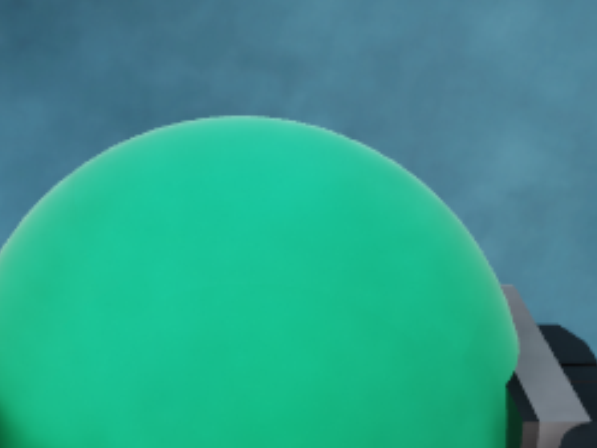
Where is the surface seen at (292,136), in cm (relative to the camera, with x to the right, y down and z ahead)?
(-0.1, -0.9, 14.1)

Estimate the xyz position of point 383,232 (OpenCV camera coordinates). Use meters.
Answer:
(0.008, 0.001, 0.132)

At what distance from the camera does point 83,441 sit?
4.88 inches

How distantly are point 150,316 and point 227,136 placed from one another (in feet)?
0.080

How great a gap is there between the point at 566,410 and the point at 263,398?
0.032 m

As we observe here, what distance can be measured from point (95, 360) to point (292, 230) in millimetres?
22

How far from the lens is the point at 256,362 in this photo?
12.2 cm

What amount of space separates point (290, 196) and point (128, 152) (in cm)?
2.0

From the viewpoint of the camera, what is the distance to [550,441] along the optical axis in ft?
0.431

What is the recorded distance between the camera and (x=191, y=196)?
130mm

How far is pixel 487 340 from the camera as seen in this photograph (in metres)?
0.136

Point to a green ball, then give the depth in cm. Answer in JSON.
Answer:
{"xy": [203, 314], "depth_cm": 12.3}

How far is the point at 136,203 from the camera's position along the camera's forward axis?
0.131 meters

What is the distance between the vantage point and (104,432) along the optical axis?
0.123 m

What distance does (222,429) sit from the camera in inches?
4.76
